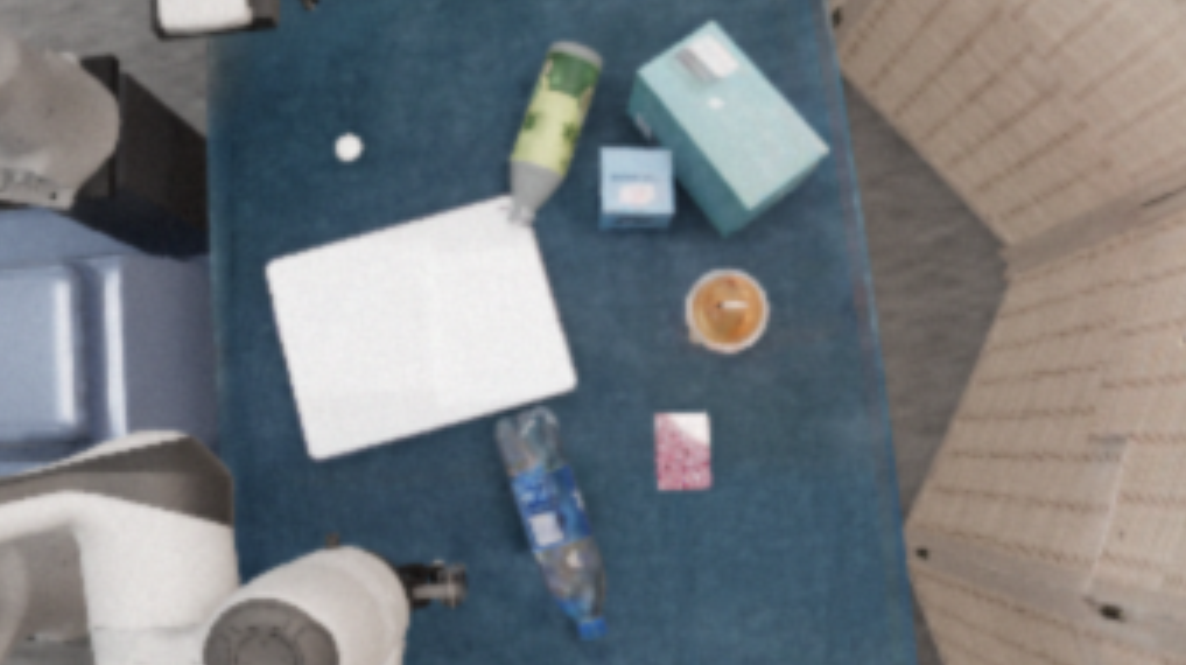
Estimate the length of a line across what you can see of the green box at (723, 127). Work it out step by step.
True span ≈ 17.8 cm
Edge pixels: (663, 52), (779, 197)
Apparent span = sqrt((779 - 663)^2 + (197 - 52)^2) = 186 px
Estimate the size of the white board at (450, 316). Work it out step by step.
True span ≈ 30.2 cm
Edge pixels: (284, 364), (552, 288)
Apparent span = sqrt((552 - 284)^2 + (364 - 288)^2) = 279 px
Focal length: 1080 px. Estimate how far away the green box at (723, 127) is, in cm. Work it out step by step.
Distance = focal length * true span / apparent span = 1080 * 17.8 / 186 = 103.4 cm
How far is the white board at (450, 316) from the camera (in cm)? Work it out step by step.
Distance = focal length * true span / apparent span = 1080 * 30.2 / 279 = 116.9 cm
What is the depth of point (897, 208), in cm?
193.4
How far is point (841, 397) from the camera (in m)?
1.131
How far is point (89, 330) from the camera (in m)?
1.140
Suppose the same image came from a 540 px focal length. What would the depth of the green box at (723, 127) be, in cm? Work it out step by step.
Distance = focal length * true span / apparent span = 540 * 17.8 / 186 = 51.7 cm
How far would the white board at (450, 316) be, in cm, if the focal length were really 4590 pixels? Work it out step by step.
Distance = focal length * true span / apparent span = 4590 * 30.2 / 279 = 496.8 cm
